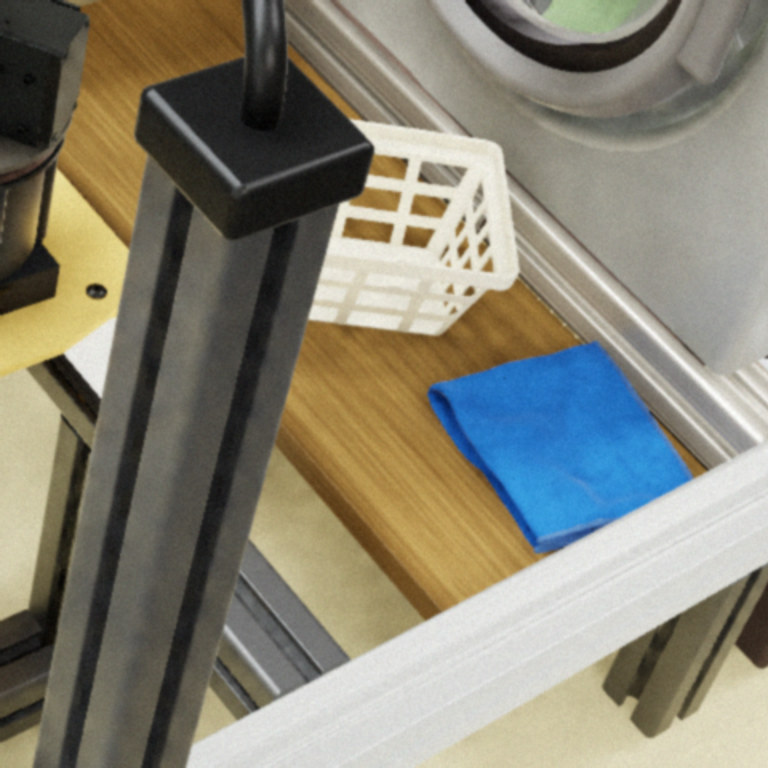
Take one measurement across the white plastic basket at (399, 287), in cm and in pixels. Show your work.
Actual span: about 10.2 cm
Opposite edges: (408, 332), (438, 133)
Span in the image = sqrt((438 - 408)^2 + (332 - 133)^2) = 201 px
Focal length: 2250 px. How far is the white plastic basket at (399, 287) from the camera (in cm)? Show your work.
Distance = focal length * actual span / span in the image = 2250 * 10.2 / 201 = 114.2 cm
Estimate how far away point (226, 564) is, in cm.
70.0
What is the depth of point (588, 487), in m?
1.054
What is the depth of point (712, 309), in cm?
107.2
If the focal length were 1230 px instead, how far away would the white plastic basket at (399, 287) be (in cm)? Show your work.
Distance = focal length * actual span / span in the image = 1230 * 10.2 / 201 = 62.4 cm
